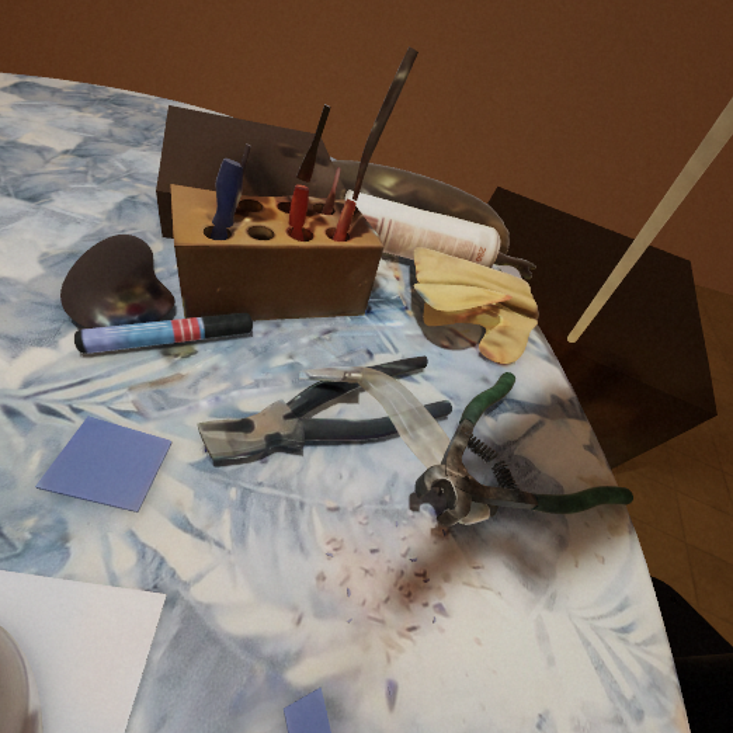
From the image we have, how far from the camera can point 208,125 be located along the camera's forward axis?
0.49 m

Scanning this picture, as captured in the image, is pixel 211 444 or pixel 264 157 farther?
pixel 264 157

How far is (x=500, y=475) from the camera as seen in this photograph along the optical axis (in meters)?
0.29

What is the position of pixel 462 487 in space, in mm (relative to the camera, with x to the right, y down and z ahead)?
(57, 77, 248)

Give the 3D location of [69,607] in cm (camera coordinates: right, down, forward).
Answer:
(-15.4, 12.4, 16.5)

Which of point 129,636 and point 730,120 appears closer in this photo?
point 730,120

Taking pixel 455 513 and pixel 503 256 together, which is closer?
pixel 455 513

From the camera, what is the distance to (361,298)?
1.250 feet

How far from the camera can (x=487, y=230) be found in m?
0.48

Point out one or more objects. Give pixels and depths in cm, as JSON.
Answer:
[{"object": "yellow cloth", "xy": [448, 281], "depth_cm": 41.8}, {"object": "black handled cutting pliers", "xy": [243, 437], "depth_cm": 24.5}]

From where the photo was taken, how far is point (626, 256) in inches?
4.56

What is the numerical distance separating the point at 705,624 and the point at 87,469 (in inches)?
35.94

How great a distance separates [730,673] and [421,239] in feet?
1.70

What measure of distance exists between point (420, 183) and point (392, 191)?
0.06 m

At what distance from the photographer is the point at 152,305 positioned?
0.999 ft

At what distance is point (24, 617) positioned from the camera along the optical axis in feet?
0.51

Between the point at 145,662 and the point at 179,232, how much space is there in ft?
0.93

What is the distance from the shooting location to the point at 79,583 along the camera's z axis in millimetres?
173
